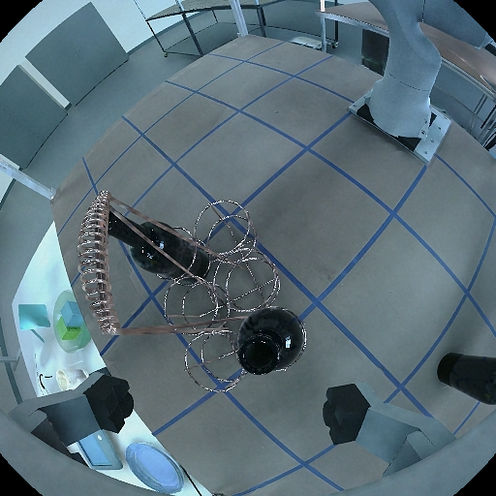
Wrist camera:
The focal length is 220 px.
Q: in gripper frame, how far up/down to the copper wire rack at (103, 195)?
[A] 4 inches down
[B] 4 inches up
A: B
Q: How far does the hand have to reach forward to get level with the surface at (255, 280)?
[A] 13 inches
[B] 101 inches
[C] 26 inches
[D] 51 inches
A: A
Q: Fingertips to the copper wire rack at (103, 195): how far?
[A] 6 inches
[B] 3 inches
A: A
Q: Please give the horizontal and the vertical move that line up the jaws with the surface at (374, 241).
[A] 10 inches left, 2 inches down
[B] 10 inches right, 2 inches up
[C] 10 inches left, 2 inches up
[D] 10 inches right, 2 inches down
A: B
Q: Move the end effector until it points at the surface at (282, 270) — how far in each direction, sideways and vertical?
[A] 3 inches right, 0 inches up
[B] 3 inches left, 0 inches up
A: A
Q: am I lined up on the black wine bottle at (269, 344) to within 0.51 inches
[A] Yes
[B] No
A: B
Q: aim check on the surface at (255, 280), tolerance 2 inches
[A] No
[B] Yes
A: B
